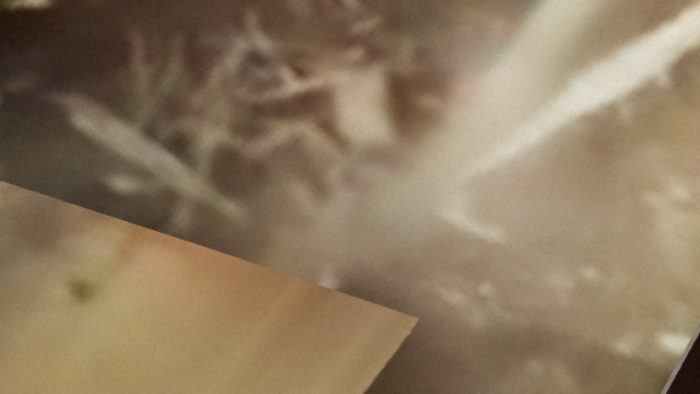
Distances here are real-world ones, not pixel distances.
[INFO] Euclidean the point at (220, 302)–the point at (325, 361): 2.7 centimeters.
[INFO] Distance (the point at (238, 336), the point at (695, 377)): 10.7 centimeters.
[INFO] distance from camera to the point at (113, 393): 30.0 centimeters.
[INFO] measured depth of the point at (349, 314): 31.4 centimeters.
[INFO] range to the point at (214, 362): 30.6 centimeters.
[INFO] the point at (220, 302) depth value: 31.2 centimeters.
